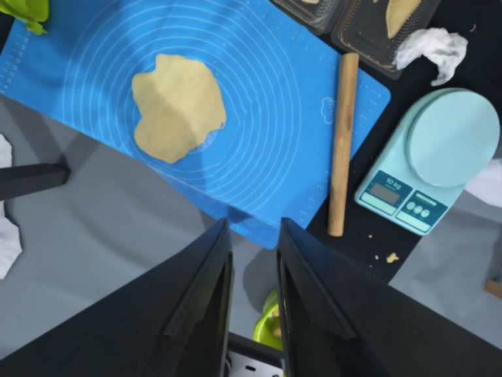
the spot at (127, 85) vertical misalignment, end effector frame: up: 36 millimetres
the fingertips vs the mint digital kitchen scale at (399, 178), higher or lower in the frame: lower
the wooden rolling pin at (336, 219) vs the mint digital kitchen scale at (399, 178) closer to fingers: the wooden rolling pin
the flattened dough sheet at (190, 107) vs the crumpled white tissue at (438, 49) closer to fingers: the flattened dough sheet
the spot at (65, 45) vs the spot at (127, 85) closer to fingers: the spot at (127, 85)
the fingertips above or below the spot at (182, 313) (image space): above
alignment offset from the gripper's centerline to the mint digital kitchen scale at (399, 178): right: 238 millimetres and down: 98 millimetres
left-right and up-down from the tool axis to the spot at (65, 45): left: 258 millimetres and up: 86 millimetres
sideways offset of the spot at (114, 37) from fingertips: left: 191 millimetres
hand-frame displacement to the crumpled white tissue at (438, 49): right: 275 millimetres, up: 83 millimetres and forward: 312 millimetres
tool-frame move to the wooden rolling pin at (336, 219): right: 139 millimetres, down: 159 millimetres and forward: 224 millimetres
